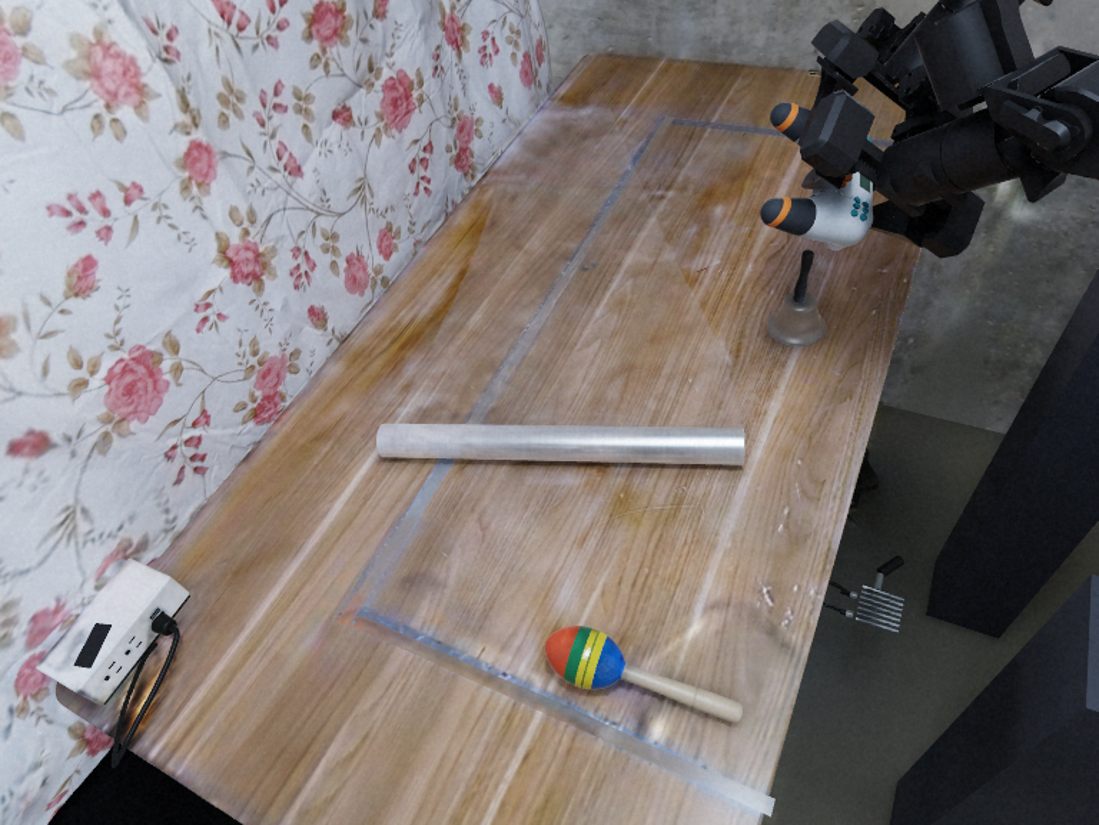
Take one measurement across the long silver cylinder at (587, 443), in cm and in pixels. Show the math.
True size ≈ 44.6 cm
Opposite edges: (376, 441), (745, 446)
Size in the image = √((745 - 376)² + (446 - 441)²) = 369 px
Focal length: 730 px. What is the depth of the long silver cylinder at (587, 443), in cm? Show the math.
Distance from the camera = focal length × true size / size in the image = 730 × 44.6 / 369 = 88.2 cm
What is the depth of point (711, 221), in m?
1.15
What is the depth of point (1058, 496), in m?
1.16
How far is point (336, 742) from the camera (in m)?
0.73
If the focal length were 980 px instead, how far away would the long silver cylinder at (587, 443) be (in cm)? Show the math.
Distance from the camera = focal length × true size / size in the image = 980 × 44.6 / 369 = 118.4 cm
